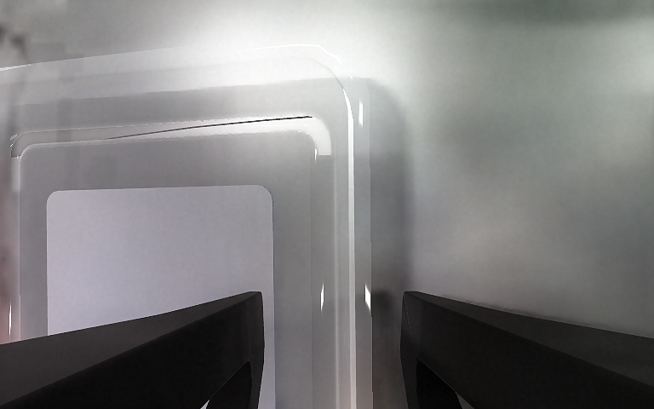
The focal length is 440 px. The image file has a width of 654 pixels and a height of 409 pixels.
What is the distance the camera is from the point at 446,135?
0.10m

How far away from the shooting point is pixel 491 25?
92mm

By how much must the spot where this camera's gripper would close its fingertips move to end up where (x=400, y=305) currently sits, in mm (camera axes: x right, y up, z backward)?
(15, 1, -12)

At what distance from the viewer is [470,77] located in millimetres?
93

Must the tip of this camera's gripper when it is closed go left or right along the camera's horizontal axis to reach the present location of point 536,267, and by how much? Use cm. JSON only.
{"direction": "right", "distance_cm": 4.2}

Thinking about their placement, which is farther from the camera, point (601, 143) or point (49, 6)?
point (49, 6)

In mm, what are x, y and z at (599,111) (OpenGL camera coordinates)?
(54, 19, -87)

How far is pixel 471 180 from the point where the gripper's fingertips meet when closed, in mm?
42

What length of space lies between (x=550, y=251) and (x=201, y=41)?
94 millimetres

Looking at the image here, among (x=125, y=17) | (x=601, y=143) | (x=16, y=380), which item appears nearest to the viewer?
(x=16, y=380)

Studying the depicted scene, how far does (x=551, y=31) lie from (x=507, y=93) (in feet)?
0.05

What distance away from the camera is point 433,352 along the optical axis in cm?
6.1

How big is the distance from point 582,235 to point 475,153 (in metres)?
0.03

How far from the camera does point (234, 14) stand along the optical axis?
0.11 meters

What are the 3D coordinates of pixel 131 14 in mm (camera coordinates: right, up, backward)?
(-51, 49, -113)

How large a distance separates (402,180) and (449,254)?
19 millimetres

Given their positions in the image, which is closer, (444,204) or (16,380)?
(16,380)

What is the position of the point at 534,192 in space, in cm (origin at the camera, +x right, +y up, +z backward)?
(4.3, 0.3, -9.1)

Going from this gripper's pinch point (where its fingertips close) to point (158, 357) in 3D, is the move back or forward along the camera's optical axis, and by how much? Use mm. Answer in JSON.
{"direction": "back", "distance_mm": 49}

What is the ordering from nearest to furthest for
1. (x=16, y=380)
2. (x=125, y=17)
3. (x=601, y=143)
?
(x=16, y=380), (x=601, y=143), (x=125, y=17)

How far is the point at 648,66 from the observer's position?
0.278ft

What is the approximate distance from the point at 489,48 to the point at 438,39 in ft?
0.04

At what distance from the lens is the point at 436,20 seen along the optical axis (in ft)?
0.31

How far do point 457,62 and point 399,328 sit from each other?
0.195 ft

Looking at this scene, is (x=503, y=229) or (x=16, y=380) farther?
(x=503, y=229)

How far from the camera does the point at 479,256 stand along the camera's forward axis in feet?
0.31

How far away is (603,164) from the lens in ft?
0.29
